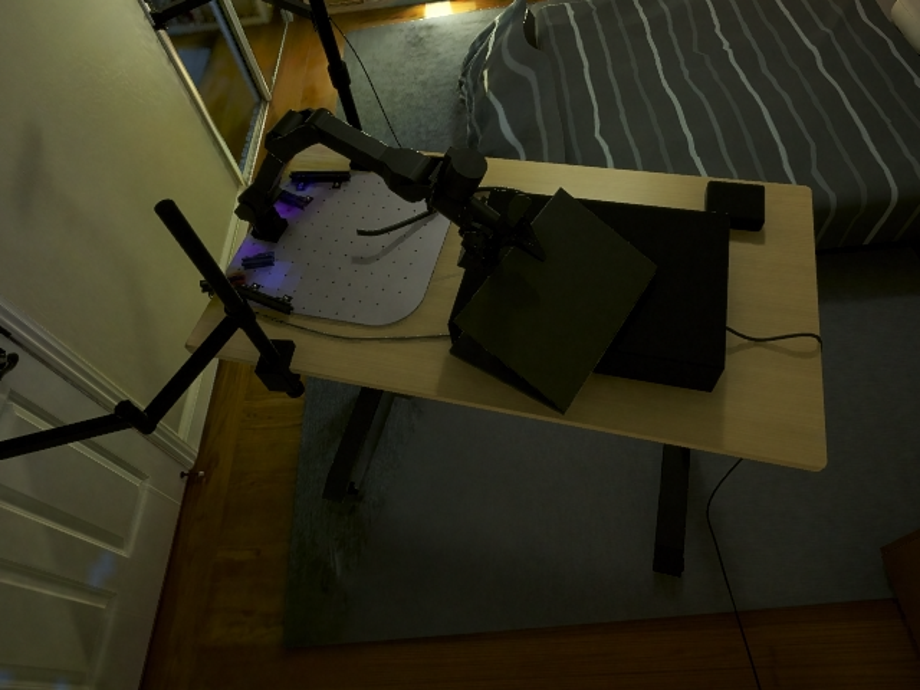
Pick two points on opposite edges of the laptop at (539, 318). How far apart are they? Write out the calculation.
Actual span ≈ 34.7 cm
Edge pixels: (500, 381), (602, 221)
Span in the image = sqrt((602 - 500)^2 + (381 - 221)^2) = 190 px
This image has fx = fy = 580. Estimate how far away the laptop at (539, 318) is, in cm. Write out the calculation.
Depth = focal length * actual span / span in the image = 580 * 34.7 / 190 = 105.9 cm
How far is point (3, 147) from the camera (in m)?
1.411
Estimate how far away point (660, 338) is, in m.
1.005
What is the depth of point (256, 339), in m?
1.075
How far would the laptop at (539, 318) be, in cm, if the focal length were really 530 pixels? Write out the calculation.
Depth = focal length * actual span / span in the image = 530 * 34.7 / 190 = 96.8 cm
